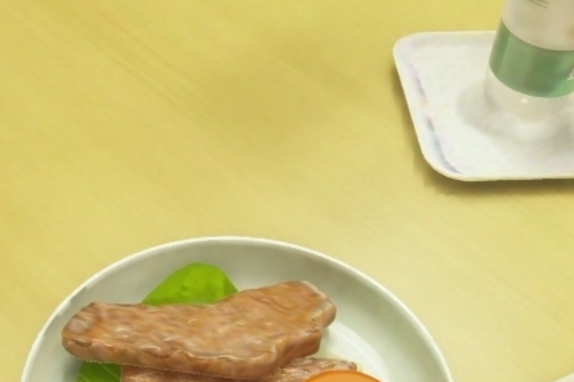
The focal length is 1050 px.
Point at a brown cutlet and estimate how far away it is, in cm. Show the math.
Pixel: (279, 322)
Endpoints: (66, 351), (331, 324)
Size in pixels = √((331 − 66)² + (351 − 324)²) = 266 px
Actual size ≈ 13.5 cm
Depth = focal length × actual size ÷ size in pixels = 1050 × 13.5 ÷ 266 = 53.3 cm
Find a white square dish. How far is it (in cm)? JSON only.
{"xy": [458, 148], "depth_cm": 66.4}
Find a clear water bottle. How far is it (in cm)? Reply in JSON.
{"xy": [541, 43], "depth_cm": 63.8}
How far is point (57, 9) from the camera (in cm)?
73.0
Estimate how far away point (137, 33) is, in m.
0.720
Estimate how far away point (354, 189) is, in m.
0.637
